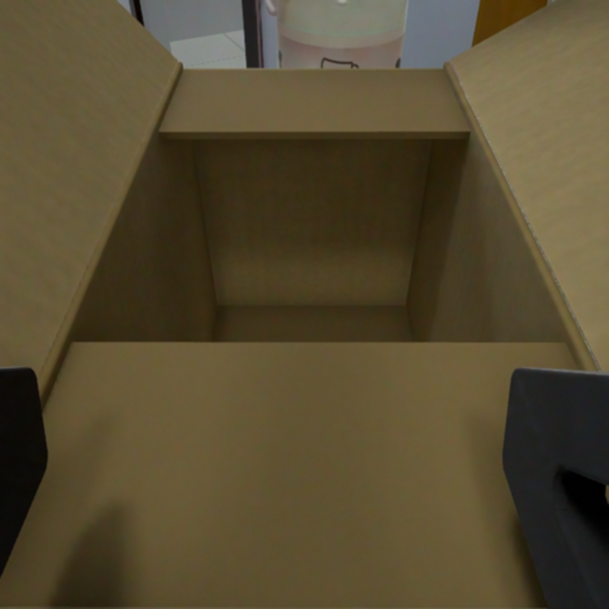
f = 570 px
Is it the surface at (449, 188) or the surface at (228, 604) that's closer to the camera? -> surface at (228, 604)
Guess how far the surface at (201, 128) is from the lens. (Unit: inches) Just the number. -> 7.2
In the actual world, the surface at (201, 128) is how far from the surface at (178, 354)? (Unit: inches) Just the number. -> 3.8
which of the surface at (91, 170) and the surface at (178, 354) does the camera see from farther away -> surface at (91, 170)
